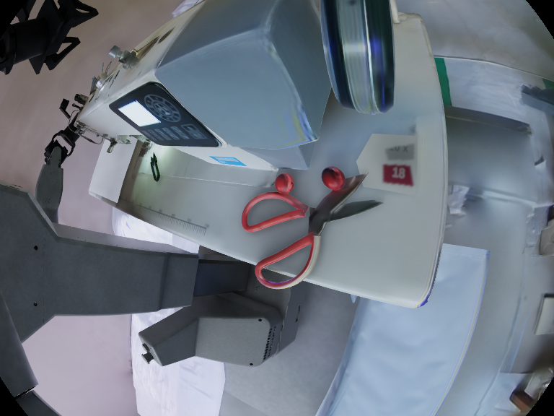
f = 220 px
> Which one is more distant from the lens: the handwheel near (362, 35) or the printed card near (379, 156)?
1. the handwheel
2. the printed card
2
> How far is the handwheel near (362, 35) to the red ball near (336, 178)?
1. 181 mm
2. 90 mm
1
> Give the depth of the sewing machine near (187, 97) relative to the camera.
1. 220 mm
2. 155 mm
2
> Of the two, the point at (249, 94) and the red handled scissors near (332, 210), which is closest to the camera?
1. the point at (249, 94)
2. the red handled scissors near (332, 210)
1
